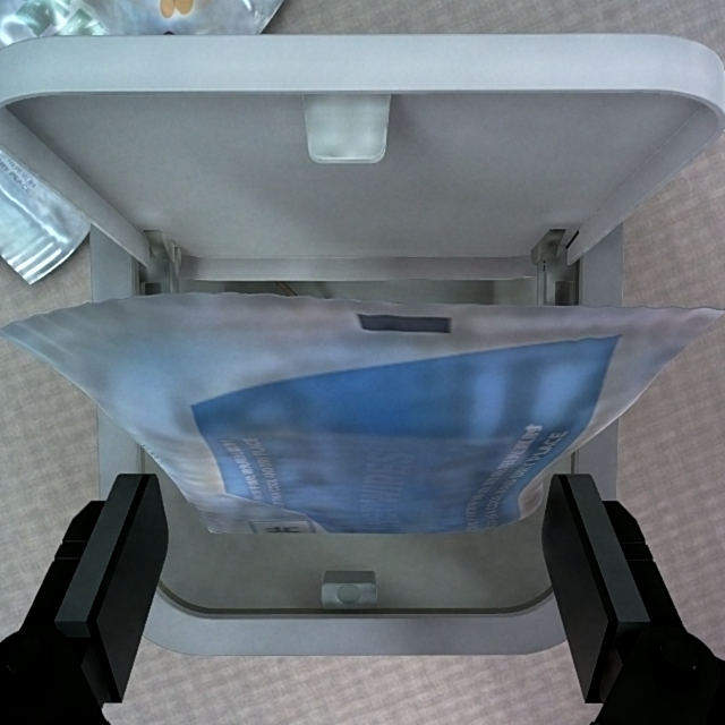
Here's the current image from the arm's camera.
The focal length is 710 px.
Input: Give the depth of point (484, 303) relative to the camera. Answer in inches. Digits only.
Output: 13.8
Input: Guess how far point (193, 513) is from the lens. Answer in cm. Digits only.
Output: 27.1
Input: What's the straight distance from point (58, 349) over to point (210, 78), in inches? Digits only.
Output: 1.7
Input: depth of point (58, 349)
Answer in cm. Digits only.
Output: 8.6
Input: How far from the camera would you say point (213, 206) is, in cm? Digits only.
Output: 16.7
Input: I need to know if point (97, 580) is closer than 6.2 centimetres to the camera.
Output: no
